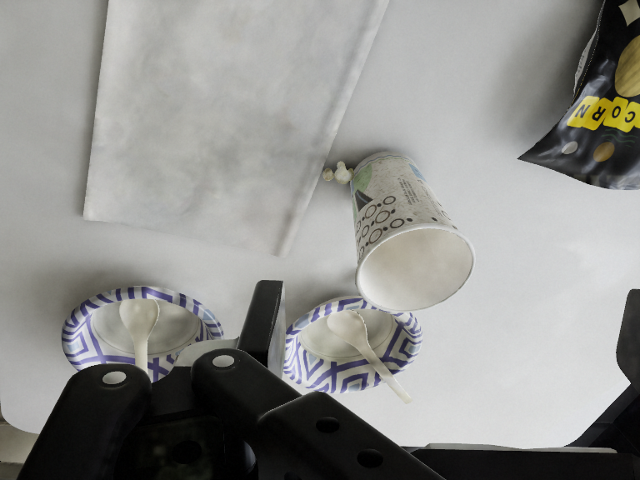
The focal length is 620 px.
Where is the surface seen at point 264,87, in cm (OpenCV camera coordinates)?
(-4.1, -11.4, 46.2)

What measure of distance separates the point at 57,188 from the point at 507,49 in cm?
37.0

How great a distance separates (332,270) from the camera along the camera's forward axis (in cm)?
60.2

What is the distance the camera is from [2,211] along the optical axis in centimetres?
50.8

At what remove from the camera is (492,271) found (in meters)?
0.631

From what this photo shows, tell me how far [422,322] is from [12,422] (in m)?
0.474

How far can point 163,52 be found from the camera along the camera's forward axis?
0.434 metres

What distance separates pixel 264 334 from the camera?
4.98 inches

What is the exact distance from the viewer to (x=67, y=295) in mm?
580

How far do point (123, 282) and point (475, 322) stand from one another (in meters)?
0.374

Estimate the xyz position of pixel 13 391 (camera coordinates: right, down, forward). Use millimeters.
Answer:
(-328, 162, 663)

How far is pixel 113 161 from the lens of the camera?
487 mm

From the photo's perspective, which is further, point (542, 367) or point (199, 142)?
point (542, 367)

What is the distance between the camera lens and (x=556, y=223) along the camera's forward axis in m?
0.598

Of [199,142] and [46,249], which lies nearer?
[199,142]

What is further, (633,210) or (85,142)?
(633,210)

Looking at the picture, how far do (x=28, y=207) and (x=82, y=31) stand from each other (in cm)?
16.6
